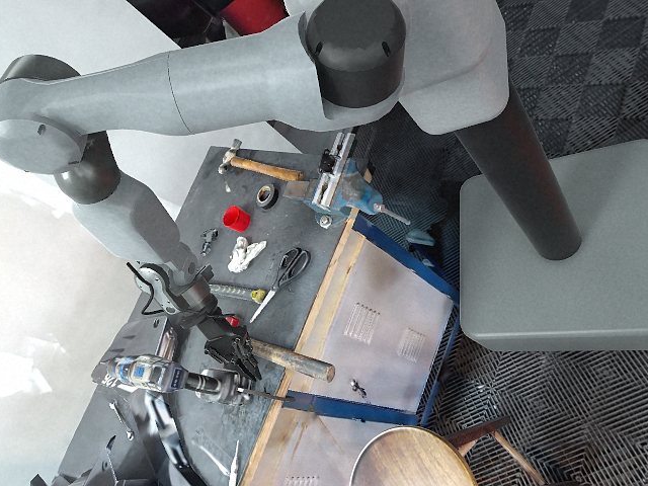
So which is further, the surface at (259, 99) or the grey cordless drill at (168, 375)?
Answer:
the grey cordless drill at (168, 375)
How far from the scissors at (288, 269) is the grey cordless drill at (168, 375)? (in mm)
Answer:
330 millimeters
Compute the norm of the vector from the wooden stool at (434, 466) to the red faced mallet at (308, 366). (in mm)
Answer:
306 millimeters
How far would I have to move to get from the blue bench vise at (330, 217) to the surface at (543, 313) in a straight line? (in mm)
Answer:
718 millimeters
